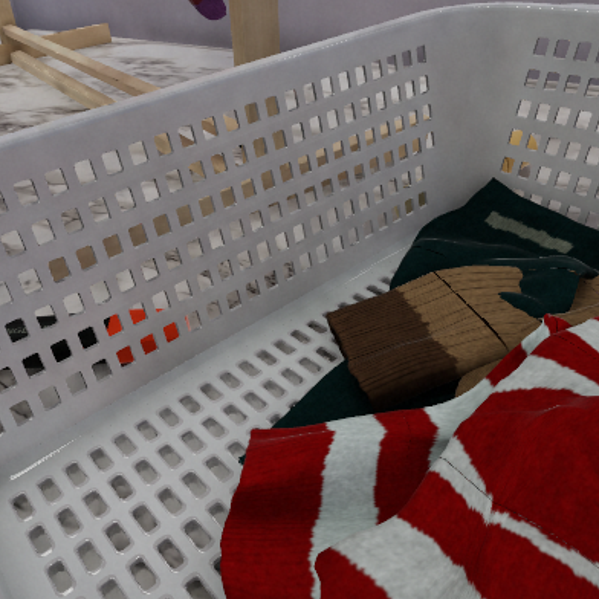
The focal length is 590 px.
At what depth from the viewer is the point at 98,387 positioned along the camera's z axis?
215 millimetres

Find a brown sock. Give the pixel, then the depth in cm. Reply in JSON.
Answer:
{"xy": [466, 318], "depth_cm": 22.2}

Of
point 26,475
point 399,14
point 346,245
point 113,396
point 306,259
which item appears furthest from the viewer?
point 399,14

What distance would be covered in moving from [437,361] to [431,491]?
5.9cm

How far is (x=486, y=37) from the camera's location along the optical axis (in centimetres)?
29.7

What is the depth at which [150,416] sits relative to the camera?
22.1 cm

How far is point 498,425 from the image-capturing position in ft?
0.541

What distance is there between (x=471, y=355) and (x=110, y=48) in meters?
0.757

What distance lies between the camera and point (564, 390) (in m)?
0.170

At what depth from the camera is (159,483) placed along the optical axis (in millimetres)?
195

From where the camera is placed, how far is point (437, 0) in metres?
0.567

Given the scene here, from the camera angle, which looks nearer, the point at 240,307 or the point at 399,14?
the point at 240,307

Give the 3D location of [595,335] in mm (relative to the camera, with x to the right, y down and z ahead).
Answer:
(91, 11, 190)

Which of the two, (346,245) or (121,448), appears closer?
(121,448)

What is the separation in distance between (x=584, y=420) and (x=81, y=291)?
0.523ft

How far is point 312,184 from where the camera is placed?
26.2cm

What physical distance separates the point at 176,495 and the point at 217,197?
0.113 metres

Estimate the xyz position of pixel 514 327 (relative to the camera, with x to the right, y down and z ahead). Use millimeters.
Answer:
(74, 10, 213)
